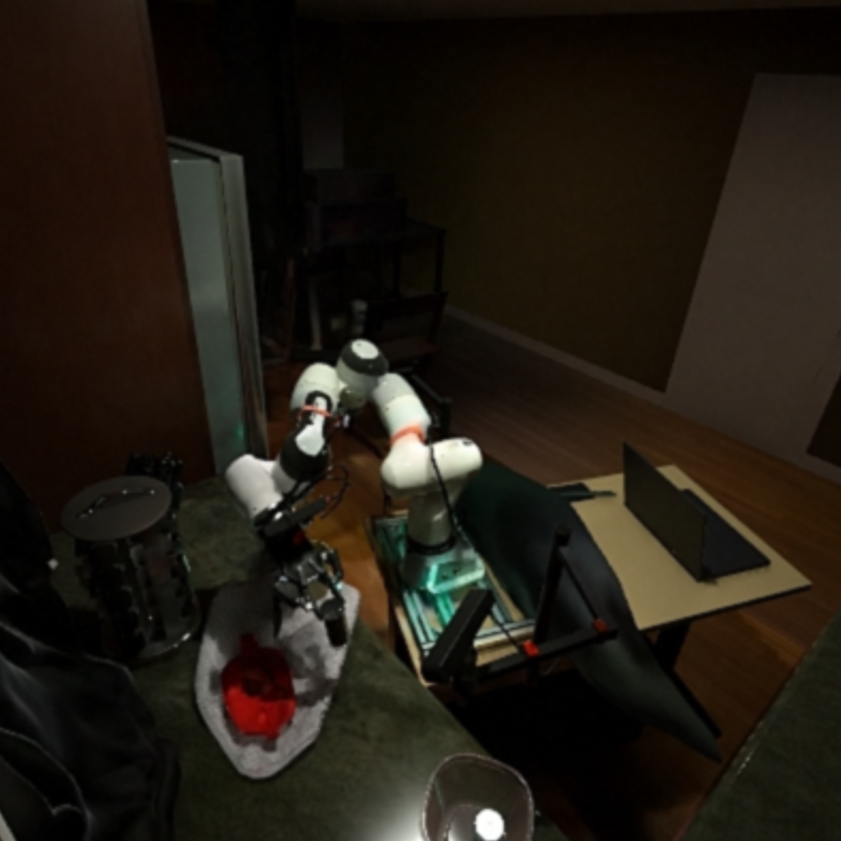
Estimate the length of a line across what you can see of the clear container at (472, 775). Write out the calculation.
Actual size ≈ 17.0 cm
Opposite edges: (422, 799), (531, 835)
Apparent size = √((531 - 422)² + (835 - 799)²) = 115 px
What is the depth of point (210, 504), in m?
1.623
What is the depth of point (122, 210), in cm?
129.5
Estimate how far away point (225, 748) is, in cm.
103.9
